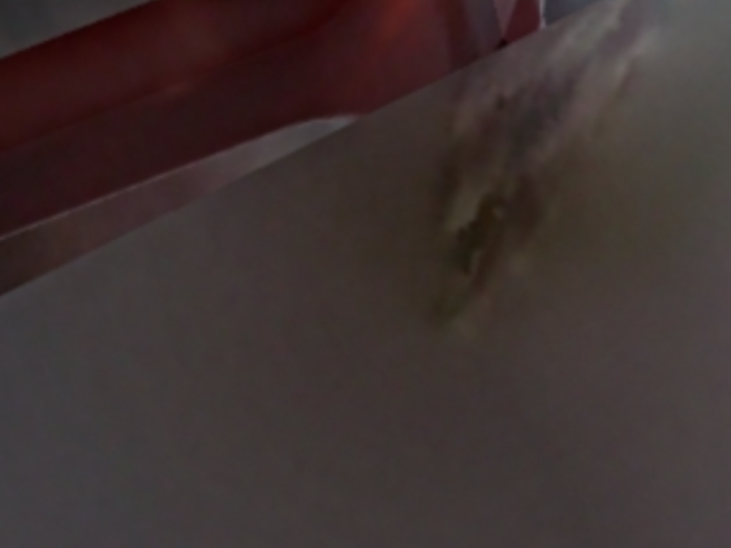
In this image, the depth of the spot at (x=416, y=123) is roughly 84.8 cm.
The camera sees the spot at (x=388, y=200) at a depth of 84.0 cm.
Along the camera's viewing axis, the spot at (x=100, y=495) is 81.1 cm out.
